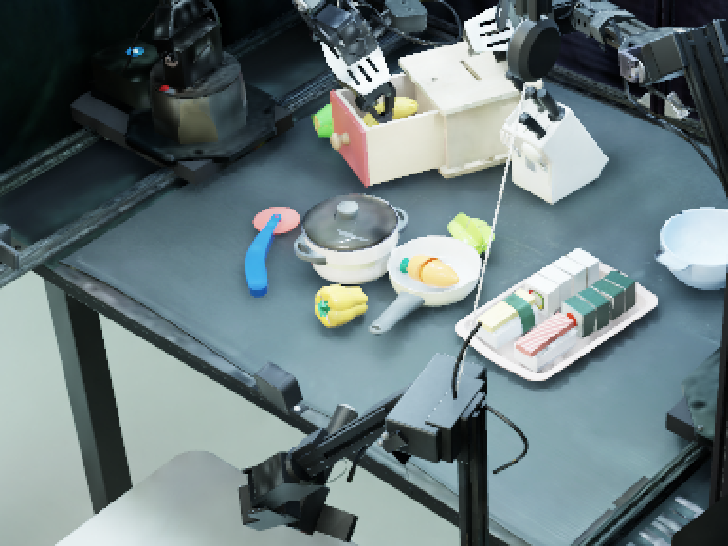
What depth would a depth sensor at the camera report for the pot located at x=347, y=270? The camera's distance to the pot located at x=347, y=270 comes out to 2.22 m.
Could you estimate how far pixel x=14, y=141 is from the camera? Pixel x=14, y=141 lies at roughly 2.45 m from the camera.
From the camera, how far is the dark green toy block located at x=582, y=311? The camera's distance to the dark green toy block located at x=582, y=311 comes out to 2.10 m.
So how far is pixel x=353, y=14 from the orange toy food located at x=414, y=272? Measured point to point, pixel x=353, y=14 and the orange toy food located at x=414, y=272 are 0.34 m apart.
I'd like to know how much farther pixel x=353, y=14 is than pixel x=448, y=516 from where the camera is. Relative to pixel x=448, y=516, pixel x=353, y=14 is further back by 0.34 m.
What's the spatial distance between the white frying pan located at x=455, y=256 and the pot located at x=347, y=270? The 3D distance between the white frying pan located at x=455, y=256 and the pot located at x=347, y=270 comes to 0.14 m.
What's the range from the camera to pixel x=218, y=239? Looking through the camera, pixel x=218, y=239 is about 2.33 m away.
